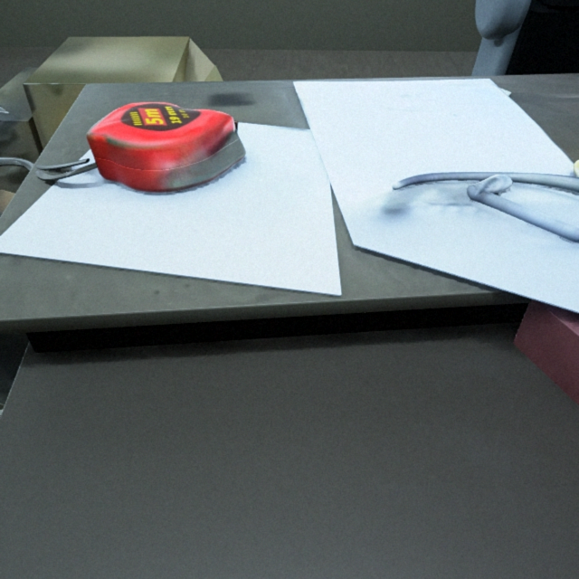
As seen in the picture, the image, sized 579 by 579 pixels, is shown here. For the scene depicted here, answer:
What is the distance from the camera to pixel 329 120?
436 mm

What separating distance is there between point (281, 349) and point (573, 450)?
15.6 centimetres

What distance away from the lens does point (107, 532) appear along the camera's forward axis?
0.734 feet

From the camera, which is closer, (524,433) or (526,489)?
(526,489)

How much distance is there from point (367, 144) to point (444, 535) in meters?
0.28

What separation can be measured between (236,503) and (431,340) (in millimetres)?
147

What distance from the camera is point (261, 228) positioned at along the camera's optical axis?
320 mm

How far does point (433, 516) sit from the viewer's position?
0.23 m

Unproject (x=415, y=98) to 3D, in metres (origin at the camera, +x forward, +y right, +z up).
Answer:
(0.474, 0.114, 0.172)

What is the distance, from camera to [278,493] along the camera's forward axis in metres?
0.24

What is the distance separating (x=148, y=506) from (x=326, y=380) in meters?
0.11

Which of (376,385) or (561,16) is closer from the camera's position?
(376,385)

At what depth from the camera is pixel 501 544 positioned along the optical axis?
221 millimetres

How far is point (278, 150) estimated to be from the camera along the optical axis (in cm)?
39.9

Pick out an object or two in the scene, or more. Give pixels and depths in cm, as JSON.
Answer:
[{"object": "paper sheet", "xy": [273, 214], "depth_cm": 33.1}, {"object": "red tape measure", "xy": [178, 163], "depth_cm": 33.7}]

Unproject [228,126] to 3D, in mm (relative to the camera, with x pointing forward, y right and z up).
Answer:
(365, -42, 113)

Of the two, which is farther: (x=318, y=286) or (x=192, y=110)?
(x=192, y=110)

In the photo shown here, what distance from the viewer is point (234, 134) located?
37.2cm
